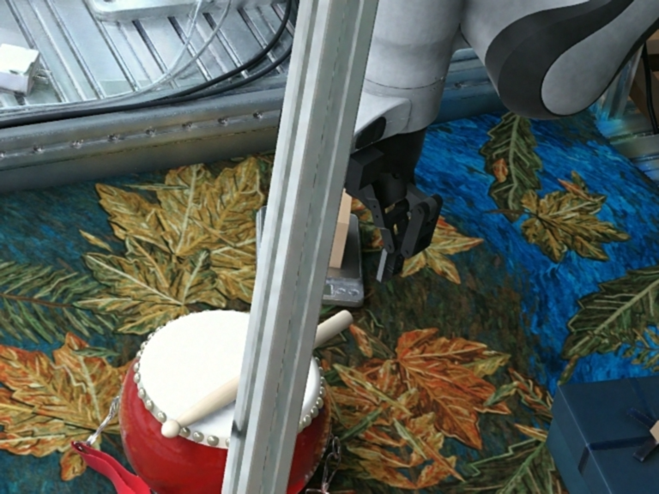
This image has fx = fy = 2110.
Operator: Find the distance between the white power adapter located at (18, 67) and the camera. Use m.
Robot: 2.12 meters.
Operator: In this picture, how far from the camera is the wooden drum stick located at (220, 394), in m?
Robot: 1.78 meters.
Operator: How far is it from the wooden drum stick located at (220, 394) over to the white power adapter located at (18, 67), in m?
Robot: 0.51 meters.
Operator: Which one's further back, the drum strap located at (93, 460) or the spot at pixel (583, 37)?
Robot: The drum strap located at (93, 460).
